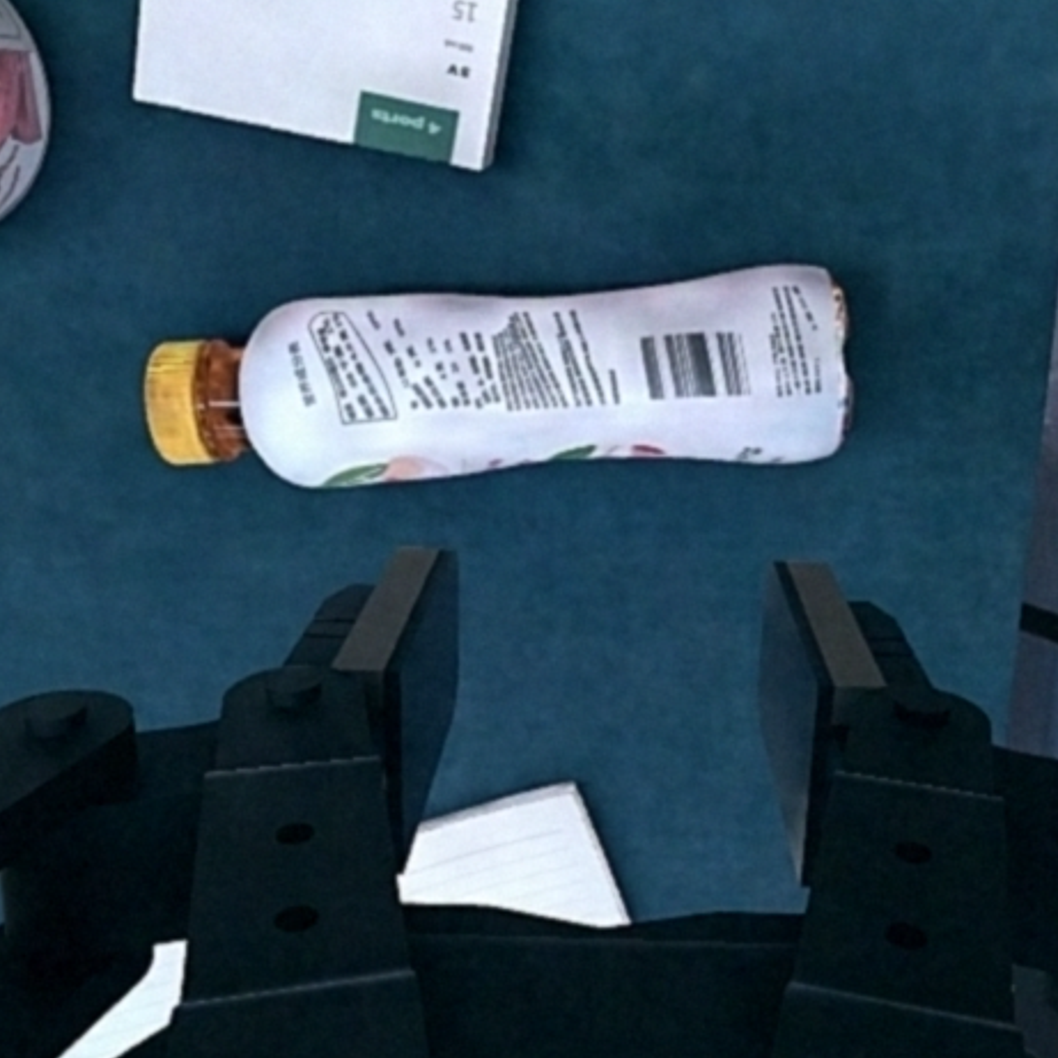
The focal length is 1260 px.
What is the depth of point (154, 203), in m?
0.421
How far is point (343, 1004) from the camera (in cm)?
6.3
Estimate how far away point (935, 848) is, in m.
0.083
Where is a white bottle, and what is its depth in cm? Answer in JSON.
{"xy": [726, 386], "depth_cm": 37.9}
